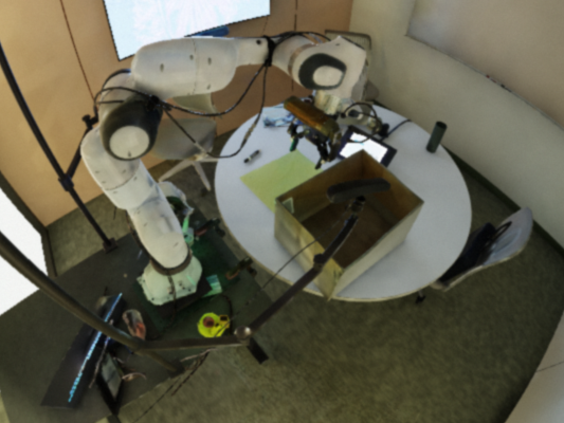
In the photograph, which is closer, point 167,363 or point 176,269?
point 167,363

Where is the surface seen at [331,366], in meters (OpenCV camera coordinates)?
(0.282, 0.891, 1.608)

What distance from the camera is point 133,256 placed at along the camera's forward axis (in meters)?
1.116

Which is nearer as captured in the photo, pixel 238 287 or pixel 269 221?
pixel 238 287

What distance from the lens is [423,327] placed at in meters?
1.735

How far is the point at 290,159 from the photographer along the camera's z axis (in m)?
1.567

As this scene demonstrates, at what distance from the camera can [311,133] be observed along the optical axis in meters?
0.779

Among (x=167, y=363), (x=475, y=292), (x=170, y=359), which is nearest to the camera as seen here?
(x=167, y=363)

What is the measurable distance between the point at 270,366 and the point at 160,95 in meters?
1.569

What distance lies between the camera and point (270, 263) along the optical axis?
1.214 meters

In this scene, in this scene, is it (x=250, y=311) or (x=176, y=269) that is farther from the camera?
(x=250, y=311)

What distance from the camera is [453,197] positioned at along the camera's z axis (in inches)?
56.85

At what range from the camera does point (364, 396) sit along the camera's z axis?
1495 millimetres

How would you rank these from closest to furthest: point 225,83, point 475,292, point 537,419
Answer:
1. point 225,83
2. point 537,419
3. point 475,292

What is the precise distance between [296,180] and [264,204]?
0.696 ft

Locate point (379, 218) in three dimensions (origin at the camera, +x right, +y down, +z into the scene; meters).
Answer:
(0.436, 0.032, 1.337)

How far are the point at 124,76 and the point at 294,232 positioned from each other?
0.741 meters

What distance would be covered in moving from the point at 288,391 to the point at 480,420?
1.242m

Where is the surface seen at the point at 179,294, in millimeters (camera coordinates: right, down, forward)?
(-343, 278, 971)

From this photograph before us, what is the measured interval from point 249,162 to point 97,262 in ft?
2.864

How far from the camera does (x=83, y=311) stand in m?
0.411

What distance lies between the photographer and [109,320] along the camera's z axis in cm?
90.4

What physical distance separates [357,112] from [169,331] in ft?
2.910
